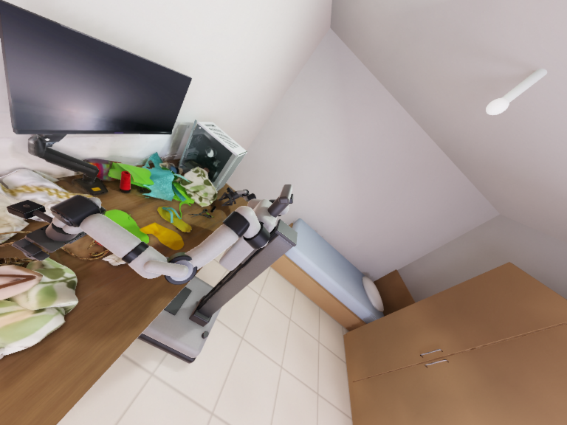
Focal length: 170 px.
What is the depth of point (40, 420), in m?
0.419
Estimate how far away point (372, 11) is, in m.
1.361
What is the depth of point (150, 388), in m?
1.036
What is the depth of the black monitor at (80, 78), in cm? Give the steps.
Real size ≈ 33.0 cm
Edge pixels: (58, 134), (97, 39)
Size in pixels = √((97 - 58)² + (134 - 39)²) = 103 px
Distance = focal length × real size / size in pixels = 170 × 33.0 / 103 = 54.5 cm
